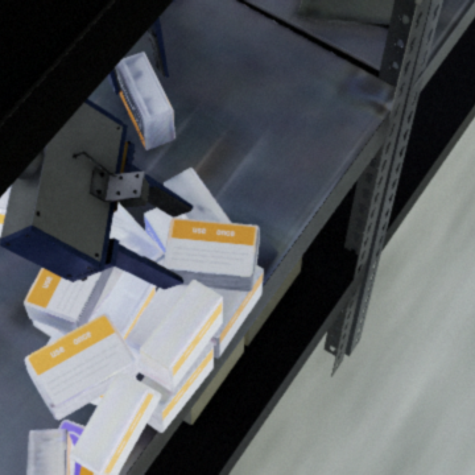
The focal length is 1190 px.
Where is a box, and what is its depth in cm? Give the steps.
Location: (226, 264)
Opposite edges: (165, 250), (257, 259)
Apparent size = √((257 − 165)² + (259 − 250)²) = 92 px
Real size ≈ 8.8 cm
Distance = focal length × real size / apparent size = 1190 × 8.8 / 92 = 113.8 cm
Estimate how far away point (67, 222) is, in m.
1.021
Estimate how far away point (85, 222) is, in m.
1.036
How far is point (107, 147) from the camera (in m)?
1.083
